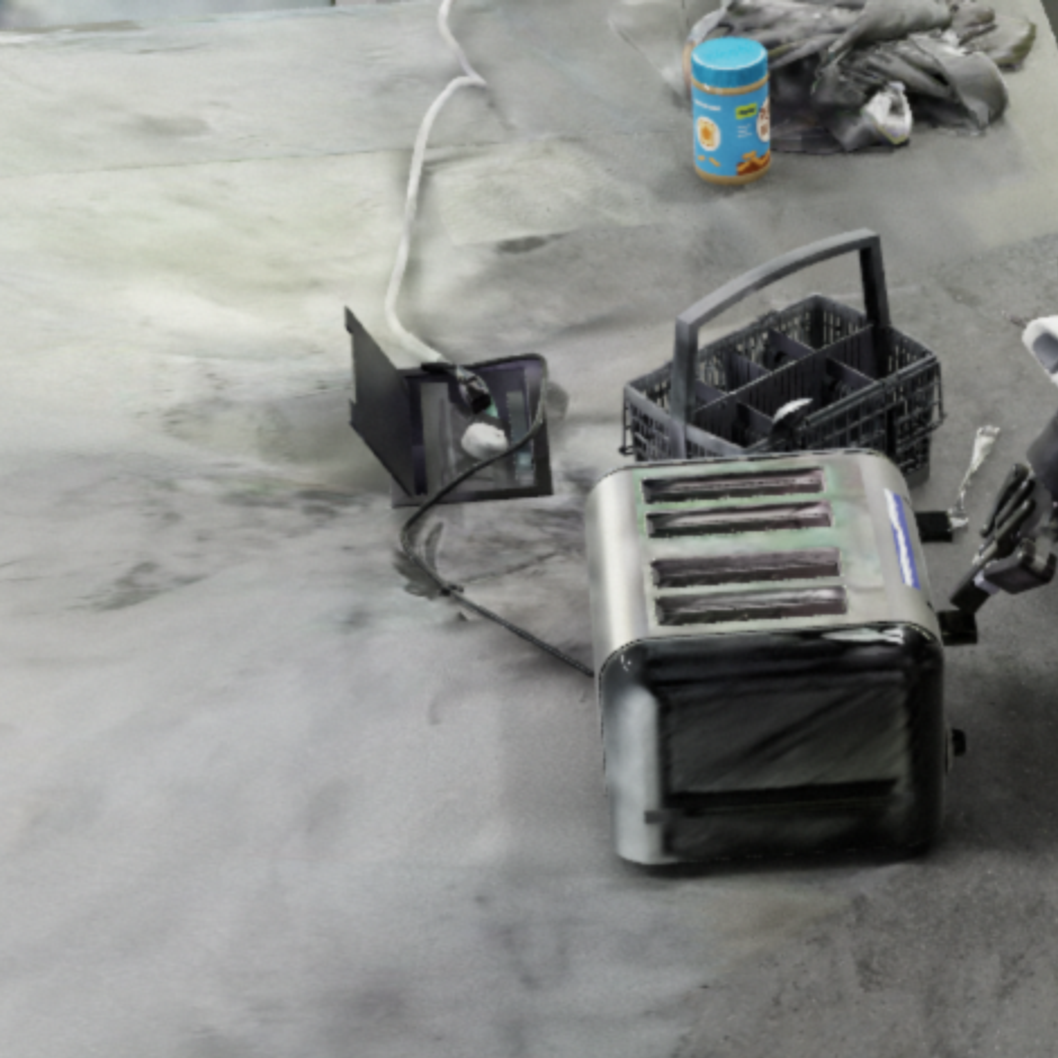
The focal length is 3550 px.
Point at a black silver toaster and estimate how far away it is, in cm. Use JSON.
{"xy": [831, 739], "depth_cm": 248.6}
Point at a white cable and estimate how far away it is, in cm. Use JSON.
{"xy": [397, 327], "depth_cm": 315.4}
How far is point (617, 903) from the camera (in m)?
2.524
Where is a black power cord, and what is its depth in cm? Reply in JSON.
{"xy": [467, 383], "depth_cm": 310.2}
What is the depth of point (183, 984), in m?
2.467
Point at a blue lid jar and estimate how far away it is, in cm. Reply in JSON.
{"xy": [719, 120], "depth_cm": 337.9}
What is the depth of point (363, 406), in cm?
298.2
